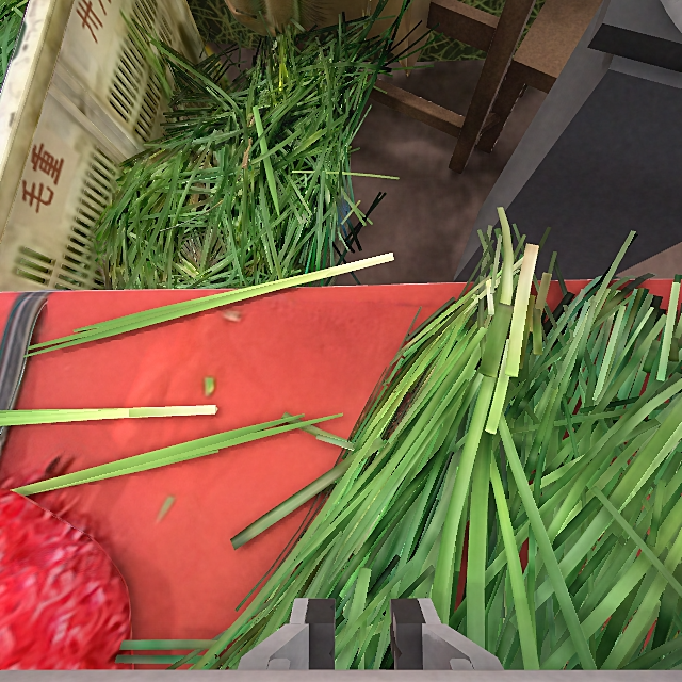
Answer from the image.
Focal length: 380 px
estimated depth of the long green leaf seen at [191, 305]	10.4 in
the point at [119, 145]/the red work board seen at [214, 346] farther from lens	The point at [119, 145]
farther one between the point at [325, 188] and the point at [307, 409]	The point at [325, 188]
further back: the point at [239, 672] or the point at [586, 246]	The point at [586, 246]
the point at [244, 648] distance from lens	8.5 in
the red work board seen at [214, 346] ↔ the point at [519, 305] distance	7.6 in
the point at [519, 305] distance to camera	7.8 in
Euclidean the point at [239, 672]–the point at [119, 145]	21.9 in
